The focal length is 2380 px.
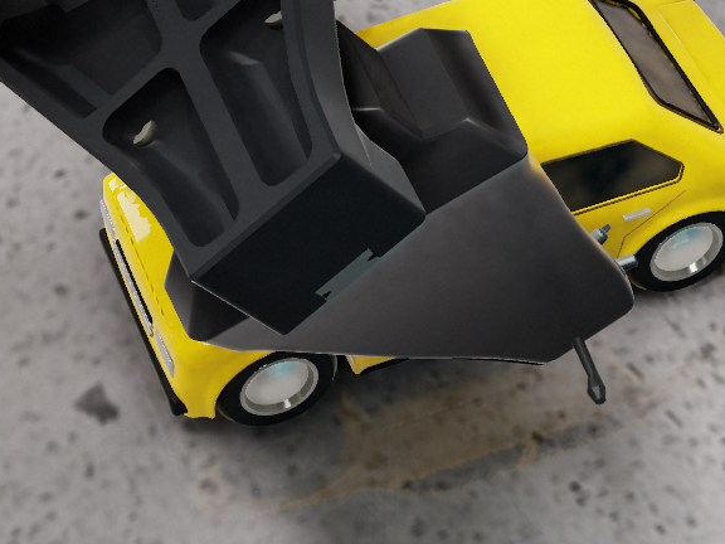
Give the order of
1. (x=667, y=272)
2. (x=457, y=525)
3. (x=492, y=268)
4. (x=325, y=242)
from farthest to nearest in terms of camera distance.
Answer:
(x=667, y=272) > (x=457, y=525) > (x=492, y=268) > (x=325, y=242)

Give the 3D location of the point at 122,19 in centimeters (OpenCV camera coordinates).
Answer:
(-2.8, -3.0, 27.9)

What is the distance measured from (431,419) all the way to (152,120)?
0.111 meters

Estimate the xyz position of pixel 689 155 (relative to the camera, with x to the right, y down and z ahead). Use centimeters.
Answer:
(4.9, -1.8, 35.9)

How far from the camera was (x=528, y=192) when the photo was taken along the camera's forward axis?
29.2 cm

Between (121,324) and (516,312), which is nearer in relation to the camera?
(516,312)

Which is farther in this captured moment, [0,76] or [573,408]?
[573,408]

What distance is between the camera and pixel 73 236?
39.5 centimetres

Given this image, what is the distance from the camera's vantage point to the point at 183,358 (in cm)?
35.0

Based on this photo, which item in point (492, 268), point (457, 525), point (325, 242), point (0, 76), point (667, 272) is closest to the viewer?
point (325, 242)

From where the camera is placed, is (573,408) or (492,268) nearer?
(492,268)

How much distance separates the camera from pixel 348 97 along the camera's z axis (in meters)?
0.270

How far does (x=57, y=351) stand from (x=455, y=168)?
0.123 m

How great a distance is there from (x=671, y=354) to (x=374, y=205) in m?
0.132

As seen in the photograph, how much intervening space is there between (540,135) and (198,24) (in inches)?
3.81

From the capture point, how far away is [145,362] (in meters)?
0.377

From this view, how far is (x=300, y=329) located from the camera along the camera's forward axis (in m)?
0.302

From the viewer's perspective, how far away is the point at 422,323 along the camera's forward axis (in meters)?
0.317

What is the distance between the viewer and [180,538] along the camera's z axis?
13.94 inches

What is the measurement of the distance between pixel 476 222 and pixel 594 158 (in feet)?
0.211

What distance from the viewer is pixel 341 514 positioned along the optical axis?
35.6 cm

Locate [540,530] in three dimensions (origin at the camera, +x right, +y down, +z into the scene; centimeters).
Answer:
(2.6, 3.8, 35.2)

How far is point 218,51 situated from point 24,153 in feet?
0.492
